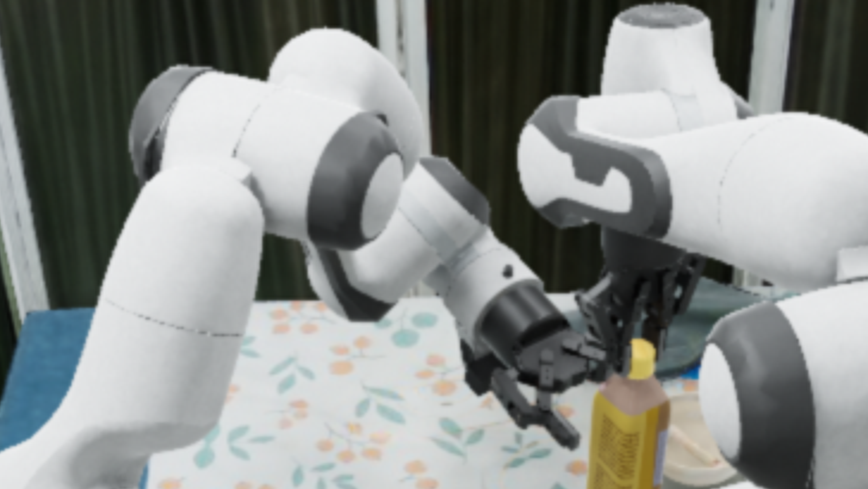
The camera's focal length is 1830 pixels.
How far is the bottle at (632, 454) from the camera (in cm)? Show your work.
Physical size: about 7.0 cm
Edge pixels: (589, 451), (665, 458)
Size in pixels = sqrt((665 - 589)^2 + (458 - 451)^2) = 76 px
Distance = focal length * physical size / size in pixels = 1830 * 7.0 / 76 = 168.6 cm
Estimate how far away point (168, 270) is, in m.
1.293
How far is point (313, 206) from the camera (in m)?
1.345
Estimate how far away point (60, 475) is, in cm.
133.5
